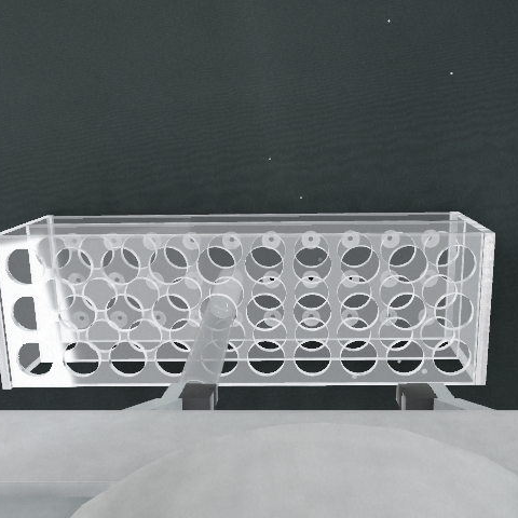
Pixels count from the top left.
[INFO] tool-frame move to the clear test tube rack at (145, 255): Left by 79 millimetres, then up by 36 millimetres, then forward by 110 millimetres
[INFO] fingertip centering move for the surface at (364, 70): Right by 35 millimetres, then up by 136 millimetres
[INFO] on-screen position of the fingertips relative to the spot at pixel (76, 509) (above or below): Above
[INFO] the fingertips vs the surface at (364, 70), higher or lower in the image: Lower
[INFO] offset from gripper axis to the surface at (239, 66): Left by 37 millimetres, then up by 139 millimetres
